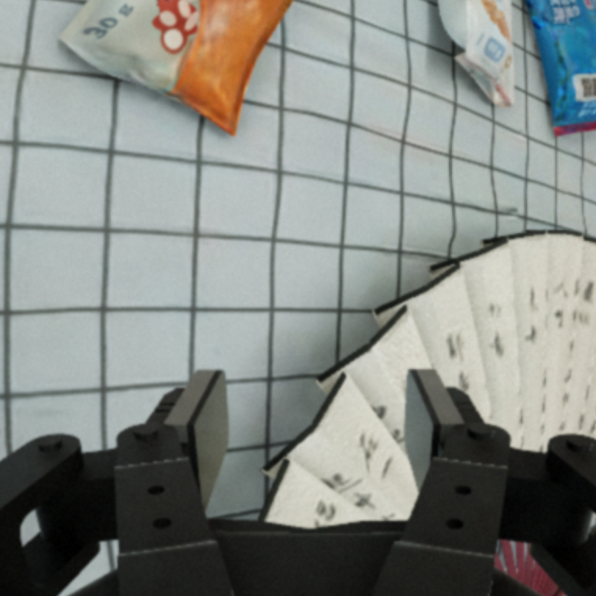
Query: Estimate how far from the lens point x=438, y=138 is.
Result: 403 millimeters
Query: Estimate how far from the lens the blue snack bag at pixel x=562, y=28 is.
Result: 455 millimeters
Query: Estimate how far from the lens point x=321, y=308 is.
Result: 351 millimeters
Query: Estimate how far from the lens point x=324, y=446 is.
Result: 267 millimeters
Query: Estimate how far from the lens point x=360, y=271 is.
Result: 366 millimeters
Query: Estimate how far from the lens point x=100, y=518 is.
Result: 107 millimeters
